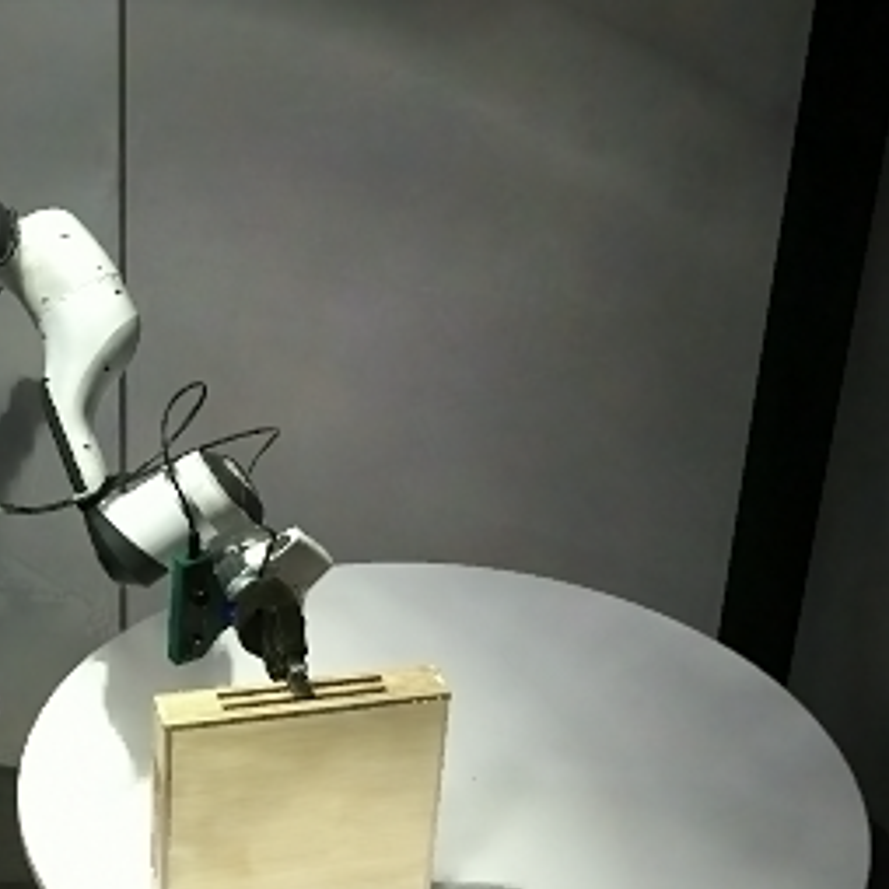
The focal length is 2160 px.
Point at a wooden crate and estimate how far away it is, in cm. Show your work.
Location: (253, 764)
Edge pixels: (150, 819), (440, 786)
Size in pixels = sqrt((440 - 150)^2 + (819 - 786)^2) = 292 px
True size ≈ 30.8 cm
Distance = focal length * true size / size in pixels = 2160 * 30.8 / 292 = 227.8 cm
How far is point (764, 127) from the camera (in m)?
3.134
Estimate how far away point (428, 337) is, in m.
3.328
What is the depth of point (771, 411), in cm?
335.9
